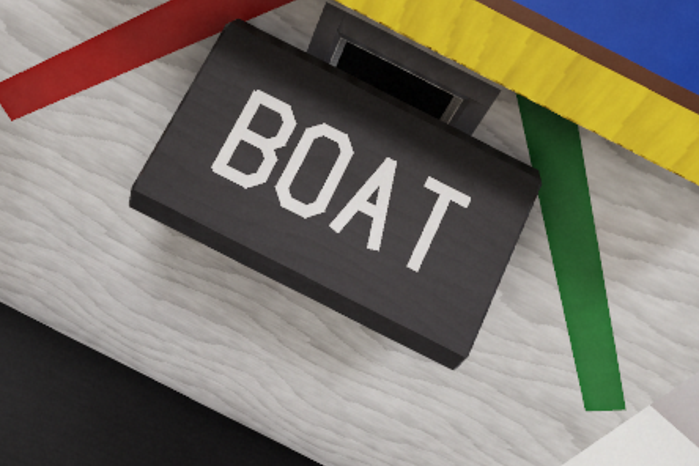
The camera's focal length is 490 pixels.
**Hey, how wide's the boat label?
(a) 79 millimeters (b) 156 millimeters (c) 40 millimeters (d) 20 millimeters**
(c) 40 millimeters

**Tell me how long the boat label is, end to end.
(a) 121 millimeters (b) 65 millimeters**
(b) 65 millimeters

